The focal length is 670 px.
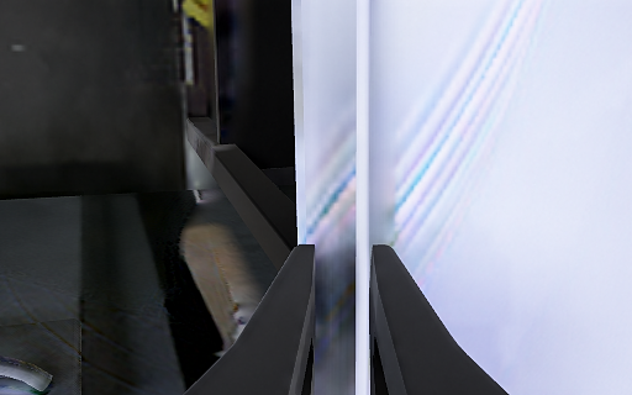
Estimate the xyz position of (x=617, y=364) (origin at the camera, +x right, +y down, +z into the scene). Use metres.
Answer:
(0.081, 0.045, 0.179)

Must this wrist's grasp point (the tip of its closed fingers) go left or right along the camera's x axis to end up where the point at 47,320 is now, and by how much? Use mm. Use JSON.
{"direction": "left", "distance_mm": 227}

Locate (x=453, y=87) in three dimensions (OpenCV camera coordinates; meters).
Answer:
(0.029, -0.023, 0.140)

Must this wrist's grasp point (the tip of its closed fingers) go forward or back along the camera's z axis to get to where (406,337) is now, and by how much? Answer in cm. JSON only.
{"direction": "back", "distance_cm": 3.5}

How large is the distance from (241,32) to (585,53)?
2.229ft

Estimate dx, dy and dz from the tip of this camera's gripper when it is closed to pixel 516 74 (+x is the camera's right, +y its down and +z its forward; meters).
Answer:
(0.039, -0.039, 0.030)

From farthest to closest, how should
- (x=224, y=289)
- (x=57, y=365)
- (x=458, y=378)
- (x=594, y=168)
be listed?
1. (x=224, y=289)
2. (x=57, y=365)
3. (x=594, y=168)
4. (x=458, y=378)

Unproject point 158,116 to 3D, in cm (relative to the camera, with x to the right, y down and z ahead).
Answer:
(-23.2, -11.9, 97.9)

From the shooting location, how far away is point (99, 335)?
1.739ft

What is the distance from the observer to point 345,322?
4.53 inches

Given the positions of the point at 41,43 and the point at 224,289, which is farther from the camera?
the point at 41,43

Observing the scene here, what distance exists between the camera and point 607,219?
16.3 centimetres

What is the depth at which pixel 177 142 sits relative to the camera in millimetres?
998

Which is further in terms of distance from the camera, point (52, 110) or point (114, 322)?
point (52, 110)

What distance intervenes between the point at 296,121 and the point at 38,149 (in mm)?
922

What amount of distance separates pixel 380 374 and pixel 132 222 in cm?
72.5

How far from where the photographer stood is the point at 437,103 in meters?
0.140

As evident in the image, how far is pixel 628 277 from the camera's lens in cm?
17.1

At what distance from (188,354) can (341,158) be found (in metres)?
0.432

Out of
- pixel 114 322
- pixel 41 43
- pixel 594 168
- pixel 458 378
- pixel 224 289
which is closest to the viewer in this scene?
pixel 458 378

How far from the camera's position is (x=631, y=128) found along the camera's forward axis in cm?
15.8

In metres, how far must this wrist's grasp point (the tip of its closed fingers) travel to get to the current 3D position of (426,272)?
0.043

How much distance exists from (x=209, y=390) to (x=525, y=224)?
0.107 m

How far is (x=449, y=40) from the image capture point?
5.38 inches

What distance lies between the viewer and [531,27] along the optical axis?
142 millimetres

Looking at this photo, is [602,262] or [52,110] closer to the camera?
[602,262]

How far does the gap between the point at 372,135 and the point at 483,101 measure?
0.026 m
